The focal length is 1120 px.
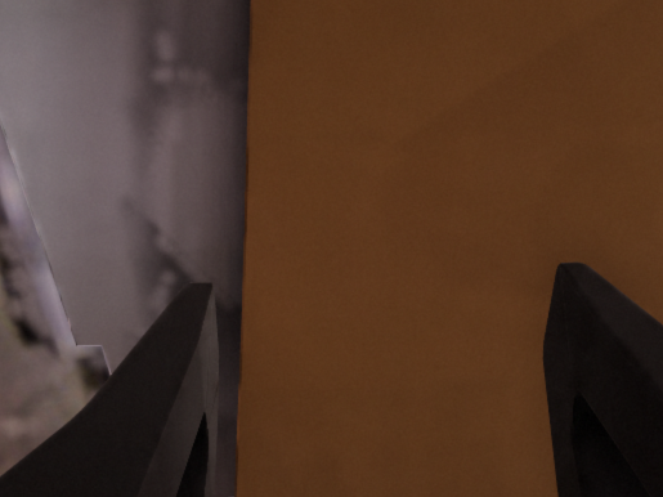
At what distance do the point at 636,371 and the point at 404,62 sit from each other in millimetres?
80

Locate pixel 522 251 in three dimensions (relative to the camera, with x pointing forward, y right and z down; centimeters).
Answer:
(17.4, 2.9, 0.0)

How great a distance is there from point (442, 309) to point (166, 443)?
0.297 feet

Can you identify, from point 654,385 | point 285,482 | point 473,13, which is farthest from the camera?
point 285,482

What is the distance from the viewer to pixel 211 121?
0.609ft

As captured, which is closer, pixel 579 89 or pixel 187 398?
pixel 187 398

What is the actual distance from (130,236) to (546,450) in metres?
0.078

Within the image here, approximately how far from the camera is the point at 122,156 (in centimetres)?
18.7

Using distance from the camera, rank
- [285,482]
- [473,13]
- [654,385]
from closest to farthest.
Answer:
[654,385] → [473,13] → [285,482]

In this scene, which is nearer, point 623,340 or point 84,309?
point 623,340

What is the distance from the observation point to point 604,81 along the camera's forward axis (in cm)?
16.6

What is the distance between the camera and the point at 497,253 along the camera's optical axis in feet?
0.570

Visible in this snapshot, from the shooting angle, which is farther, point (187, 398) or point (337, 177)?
point (337, 177)

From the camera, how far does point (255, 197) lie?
0.555 ft

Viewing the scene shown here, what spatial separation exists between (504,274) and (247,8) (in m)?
0.059

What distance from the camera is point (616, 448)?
11.5 cm

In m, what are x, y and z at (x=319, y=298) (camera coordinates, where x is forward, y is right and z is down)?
(0.175, -0.002, 0.008)

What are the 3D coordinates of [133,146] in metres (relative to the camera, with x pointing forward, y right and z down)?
(0.187, -0.033, -0.017)

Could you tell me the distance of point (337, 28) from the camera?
16.2 cm

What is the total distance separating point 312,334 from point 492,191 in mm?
36

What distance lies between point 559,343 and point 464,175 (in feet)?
0.172

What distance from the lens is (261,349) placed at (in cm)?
17.7

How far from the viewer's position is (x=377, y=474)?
0.607ft
